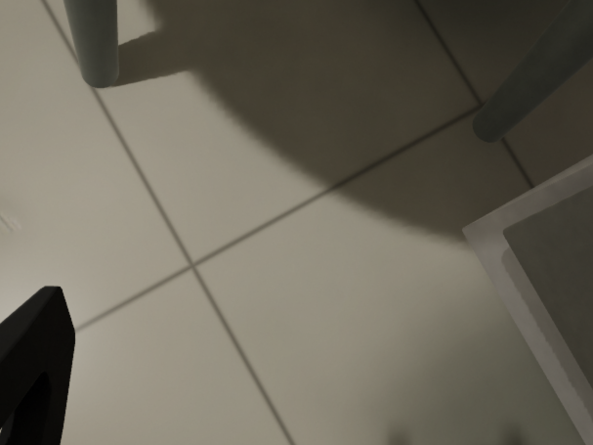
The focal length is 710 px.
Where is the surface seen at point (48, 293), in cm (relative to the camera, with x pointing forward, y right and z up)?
(11.9, -4.2, -1.2)

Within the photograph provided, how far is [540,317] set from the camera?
86.2cm

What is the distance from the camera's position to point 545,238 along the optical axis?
0.672m

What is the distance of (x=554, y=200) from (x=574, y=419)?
0.337 meters

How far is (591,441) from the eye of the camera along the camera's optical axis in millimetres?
890

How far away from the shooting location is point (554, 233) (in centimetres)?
65.5

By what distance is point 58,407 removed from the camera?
0.122 m

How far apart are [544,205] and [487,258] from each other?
18.6 cm

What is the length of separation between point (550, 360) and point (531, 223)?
0.286 m

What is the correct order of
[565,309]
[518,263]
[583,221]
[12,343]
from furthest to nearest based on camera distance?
[518,263] → [565,309] → [583,221] → [12,343]

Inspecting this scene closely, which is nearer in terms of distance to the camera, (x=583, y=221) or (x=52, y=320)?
(x=52, y=320)

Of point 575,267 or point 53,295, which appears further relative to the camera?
point 575,267

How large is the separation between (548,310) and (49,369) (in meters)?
0.682

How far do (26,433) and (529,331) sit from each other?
0.866 metres

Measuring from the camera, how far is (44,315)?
0.115 metres

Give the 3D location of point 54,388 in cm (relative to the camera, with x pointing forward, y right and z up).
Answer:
(12.0, -4.1, -2.8)

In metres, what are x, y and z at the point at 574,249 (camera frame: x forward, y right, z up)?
(0.638, 0.249, -0.025)

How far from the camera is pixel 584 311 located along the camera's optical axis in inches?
26.31

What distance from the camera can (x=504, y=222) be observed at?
0.837 meters

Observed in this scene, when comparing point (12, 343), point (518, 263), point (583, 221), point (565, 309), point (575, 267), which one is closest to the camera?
point (12, 343)

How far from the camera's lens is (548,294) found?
0.713m

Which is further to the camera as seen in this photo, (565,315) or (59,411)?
(565,315)

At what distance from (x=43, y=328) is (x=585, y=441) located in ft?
3.044
